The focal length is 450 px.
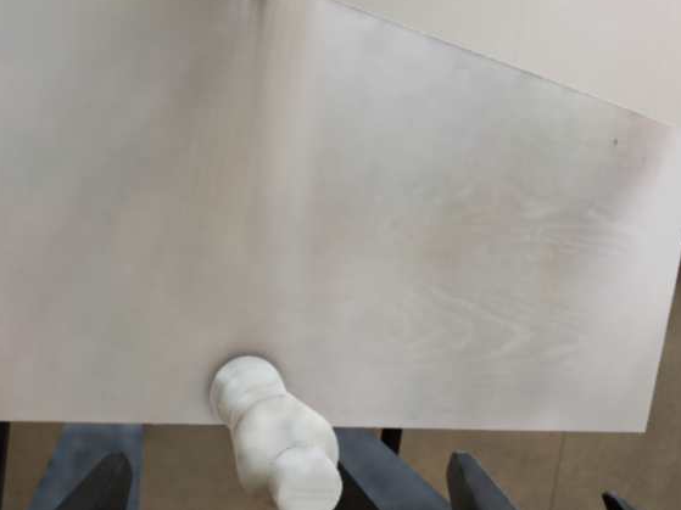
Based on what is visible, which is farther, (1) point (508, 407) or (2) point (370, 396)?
(1) point (508, 407)

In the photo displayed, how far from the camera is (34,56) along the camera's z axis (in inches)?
12.98

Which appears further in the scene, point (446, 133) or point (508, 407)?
point (508, 407)

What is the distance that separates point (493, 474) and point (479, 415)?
118.4 cm

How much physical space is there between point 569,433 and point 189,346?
5.442ft

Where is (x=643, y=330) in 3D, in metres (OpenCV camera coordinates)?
(0.394, 0.101, 0.613)

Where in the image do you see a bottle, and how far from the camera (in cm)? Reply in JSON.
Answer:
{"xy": [274, 425], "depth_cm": 26.3}

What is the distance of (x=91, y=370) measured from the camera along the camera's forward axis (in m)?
0.352

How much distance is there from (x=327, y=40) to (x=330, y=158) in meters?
0.105

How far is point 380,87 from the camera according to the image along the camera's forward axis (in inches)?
17.53

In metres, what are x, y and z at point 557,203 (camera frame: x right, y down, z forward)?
(0.247, -0.057, 0.542)

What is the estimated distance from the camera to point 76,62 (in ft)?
1.119

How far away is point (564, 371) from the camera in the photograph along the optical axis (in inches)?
22.15

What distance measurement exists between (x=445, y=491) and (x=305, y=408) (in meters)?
1.368

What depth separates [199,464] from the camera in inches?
43.64

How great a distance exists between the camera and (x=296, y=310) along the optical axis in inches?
16.59

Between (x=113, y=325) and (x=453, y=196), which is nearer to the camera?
(x=113, y=325)

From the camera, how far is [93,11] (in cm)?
34.5
